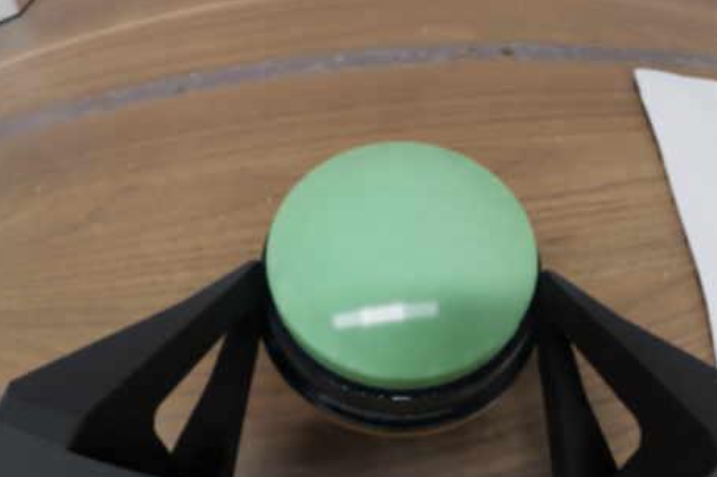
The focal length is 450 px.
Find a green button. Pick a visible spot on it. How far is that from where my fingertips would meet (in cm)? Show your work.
Where the fingertips would meet: pixel (401, 284), depth ≈ 12.0 cm
Green button: pixel (392, 307), depth ≈ 9.6 cm
Forward = object depth - fingertip depth = 9.6 - 12.0 = -2.4 cm
Right of the fingertips ≈ -0.3 cm
Down from the fingertips ≈ 0.2 cm
Distance = √(forward² + right² + down²) = √((-2.4)² + (-0.3)² + 0.2²) = 2.4 cm
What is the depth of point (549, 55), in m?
0.260
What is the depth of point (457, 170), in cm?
12.0
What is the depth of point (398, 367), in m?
0.094
